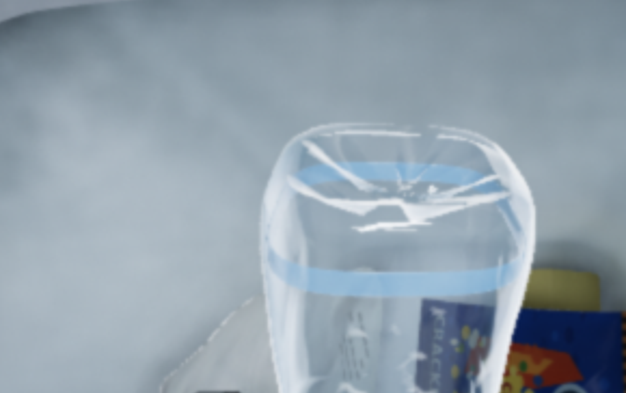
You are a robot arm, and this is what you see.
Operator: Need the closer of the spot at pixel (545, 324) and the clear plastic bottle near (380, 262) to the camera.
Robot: the clear plastic bottle near (380, 262)
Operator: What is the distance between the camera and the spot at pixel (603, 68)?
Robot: 3.5 inches
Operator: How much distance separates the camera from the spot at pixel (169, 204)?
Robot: 5.7 inches
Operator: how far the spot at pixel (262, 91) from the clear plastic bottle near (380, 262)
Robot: 2.0 inches
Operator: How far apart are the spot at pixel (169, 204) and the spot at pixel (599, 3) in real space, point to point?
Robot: 4.6 inches
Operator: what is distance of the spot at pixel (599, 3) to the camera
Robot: 2.8 inches
